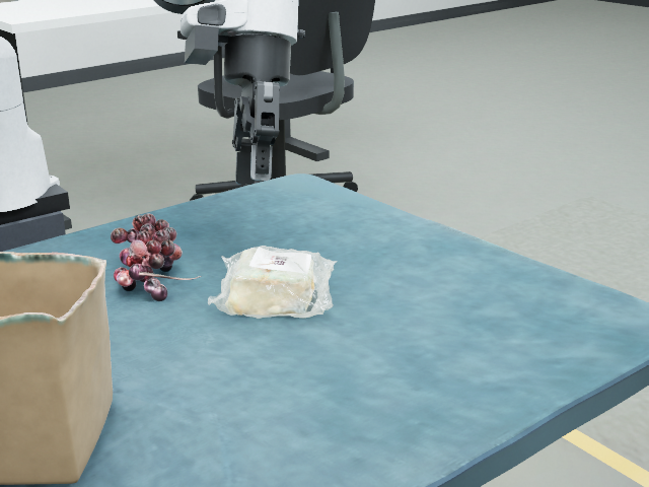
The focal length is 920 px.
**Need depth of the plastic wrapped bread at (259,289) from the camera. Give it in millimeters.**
1035

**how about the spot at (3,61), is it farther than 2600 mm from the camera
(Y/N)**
N

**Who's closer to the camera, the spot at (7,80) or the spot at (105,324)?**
spot at (105,324)

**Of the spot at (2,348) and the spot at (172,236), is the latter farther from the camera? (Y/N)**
Y

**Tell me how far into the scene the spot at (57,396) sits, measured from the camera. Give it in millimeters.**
738

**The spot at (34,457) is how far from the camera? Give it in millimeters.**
763

